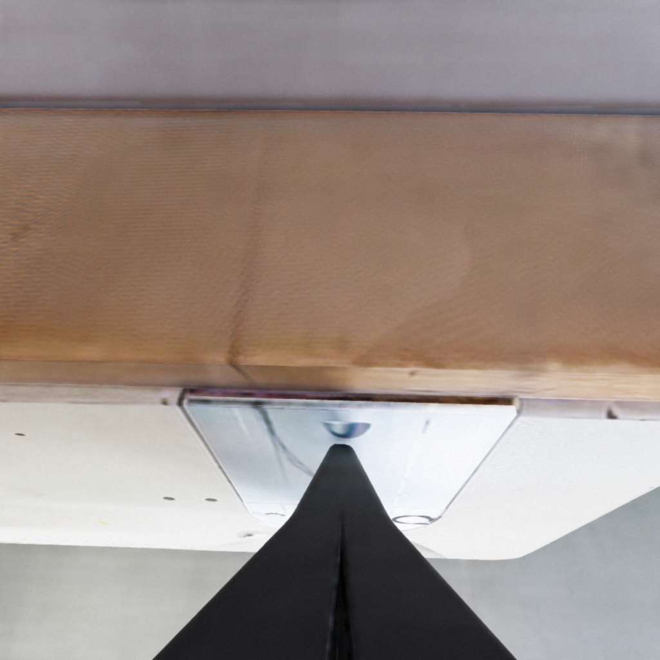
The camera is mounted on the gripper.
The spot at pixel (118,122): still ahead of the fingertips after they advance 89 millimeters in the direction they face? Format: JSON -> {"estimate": false}
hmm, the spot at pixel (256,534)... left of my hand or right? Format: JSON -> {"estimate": "left"}
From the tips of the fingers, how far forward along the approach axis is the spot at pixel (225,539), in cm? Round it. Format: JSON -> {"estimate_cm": 6}
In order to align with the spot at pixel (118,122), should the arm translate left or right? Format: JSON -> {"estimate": "left"}
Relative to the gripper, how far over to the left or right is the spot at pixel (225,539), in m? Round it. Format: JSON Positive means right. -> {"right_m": -0.05}
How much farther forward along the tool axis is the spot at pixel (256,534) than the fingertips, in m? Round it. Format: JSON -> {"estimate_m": 0.06}
